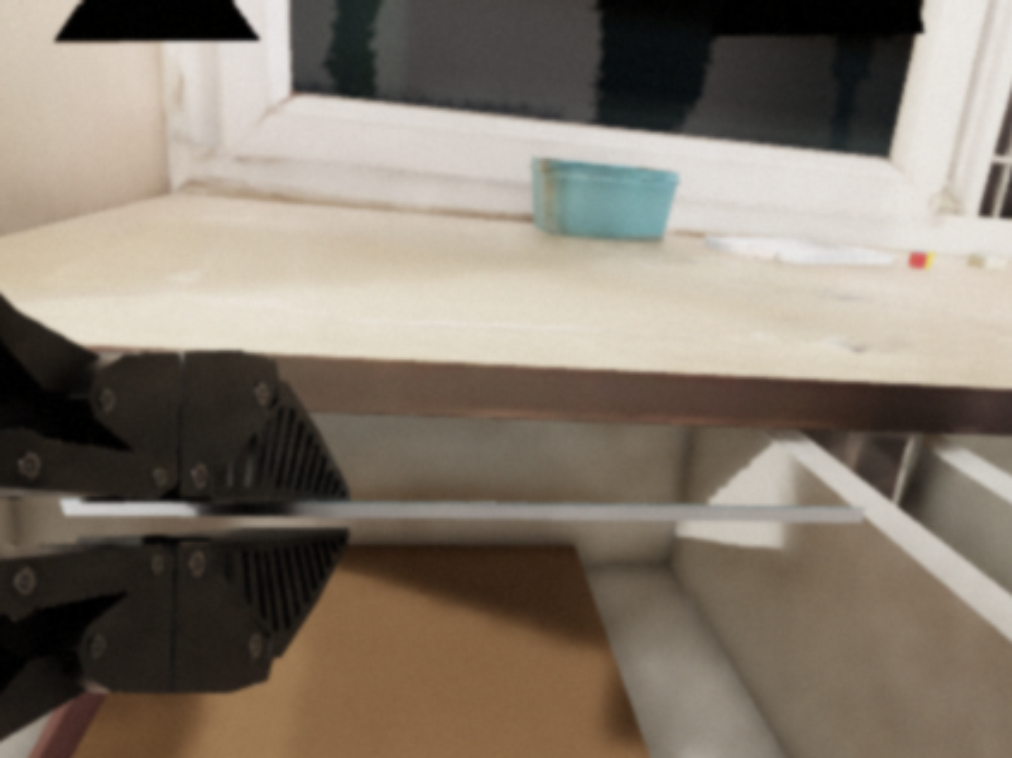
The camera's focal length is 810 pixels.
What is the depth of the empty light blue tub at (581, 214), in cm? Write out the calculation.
Real size ≈ 13.2 cm
Opposite edges: (532, 195), (670, 208)
Apparent size = √((670 − 532)² + (208 − 195)²) = 139 px
Depth = focal length × real size / apparent size = 810 × 13.2 / 139 = 76.9 cm
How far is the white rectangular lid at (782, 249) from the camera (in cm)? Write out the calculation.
Real size ≈ 19.8 cm
Opposite edges: (705, 242), (899, 261)
Apparent size = √((899 − 705)² + (261 − 242)²) = 195 px
Depth = focal length × real size / apparent size = 810 × 19.8 / 195 = 82.2 cm
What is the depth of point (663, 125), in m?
0.859
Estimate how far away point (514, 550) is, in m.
0.446
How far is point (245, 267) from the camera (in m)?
0.445
